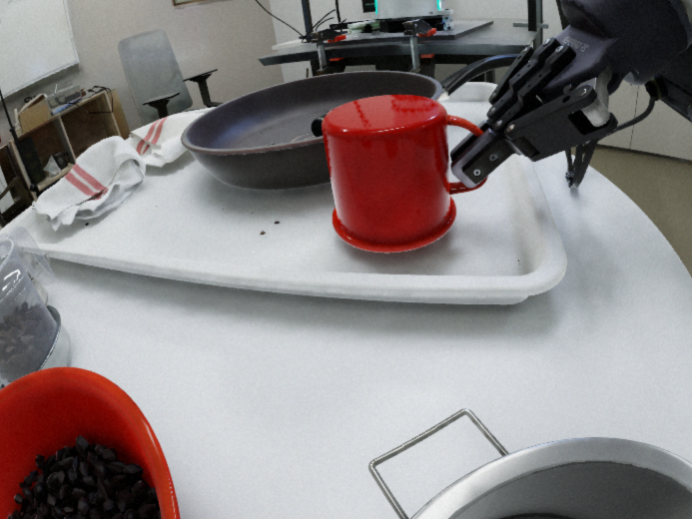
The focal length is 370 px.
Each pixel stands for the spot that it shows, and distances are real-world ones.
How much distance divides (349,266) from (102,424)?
0.577ft

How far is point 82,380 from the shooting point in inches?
5.29

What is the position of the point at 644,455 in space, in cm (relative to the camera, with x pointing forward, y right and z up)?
(6.3, 7.2, -5.4)

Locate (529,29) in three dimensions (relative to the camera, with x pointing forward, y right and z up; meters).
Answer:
(0.672, 0.424, 0.541)

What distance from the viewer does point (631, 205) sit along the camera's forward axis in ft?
0.796

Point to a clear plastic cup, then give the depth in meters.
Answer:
(0, 328), 0.161 meters

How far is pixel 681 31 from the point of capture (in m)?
0.107

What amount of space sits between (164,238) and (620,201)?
0.409 m

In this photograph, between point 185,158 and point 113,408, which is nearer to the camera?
point 113,408

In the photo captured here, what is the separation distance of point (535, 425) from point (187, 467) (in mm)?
164

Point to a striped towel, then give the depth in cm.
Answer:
(116, 173), 41.4 cm

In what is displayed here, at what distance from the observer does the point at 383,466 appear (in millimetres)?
143

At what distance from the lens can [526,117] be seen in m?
0.167

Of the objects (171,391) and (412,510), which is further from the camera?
(171,391)

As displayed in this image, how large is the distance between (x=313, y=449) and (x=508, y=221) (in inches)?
7.96

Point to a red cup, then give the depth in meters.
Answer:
(381,173), 0.202 meters

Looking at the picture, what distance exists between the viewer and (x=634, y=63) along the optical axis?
0.129 m

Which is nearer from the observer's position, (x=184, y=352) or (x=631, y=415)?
(x=631, y=415)

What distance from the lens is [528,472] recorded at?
0.072m

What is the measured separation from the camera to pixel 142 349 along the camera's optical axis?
0.219 metres
